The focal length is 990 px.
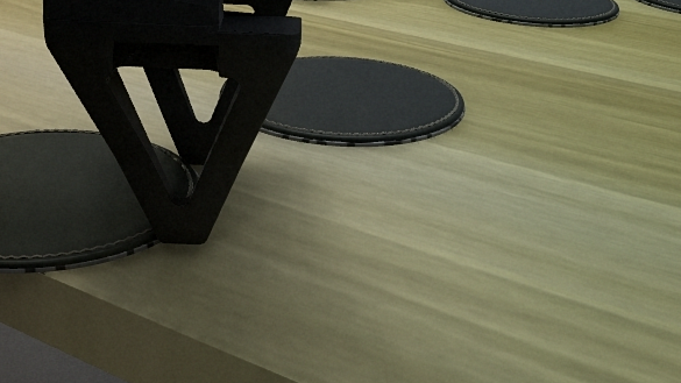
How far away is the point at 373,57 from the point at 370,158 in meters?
0.130

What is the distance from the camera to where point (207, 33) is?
0.255m

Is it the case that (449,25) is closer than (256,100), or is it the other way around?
(256,100)

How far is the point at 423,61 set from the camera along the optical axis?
492 millimetres

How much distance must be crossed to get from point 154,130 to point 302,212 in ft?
0.296

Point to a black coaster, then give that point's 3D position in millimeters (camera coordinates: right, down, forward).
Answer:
(8, 228), at (-102, 11, 300)

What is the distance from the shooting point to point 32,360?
1491 millimetres

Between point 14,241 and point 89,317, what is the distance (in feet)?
0.117

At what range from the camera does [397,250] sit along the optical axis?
0.310 m

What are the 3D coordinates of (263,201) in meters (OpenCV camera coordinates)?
(-0.026, 0.004, 0.336)

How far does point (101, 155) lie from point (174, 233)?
0.232 feet

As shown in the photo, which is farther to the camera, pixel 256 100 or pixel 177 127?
pixel 177 127

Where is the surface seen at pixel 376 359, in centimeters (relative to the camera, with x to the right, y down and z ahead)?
(0.9, 4.3, 25.5)

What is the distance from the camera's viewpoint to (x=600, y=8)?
0.591 m

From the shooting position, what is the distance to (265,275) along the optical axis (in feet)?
0.956

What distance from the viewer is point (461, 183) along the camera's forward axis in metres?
0.360

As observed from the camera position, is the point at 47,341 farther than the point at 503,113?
No

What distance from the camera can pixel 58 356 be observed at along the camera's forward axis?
150.3 centimetres
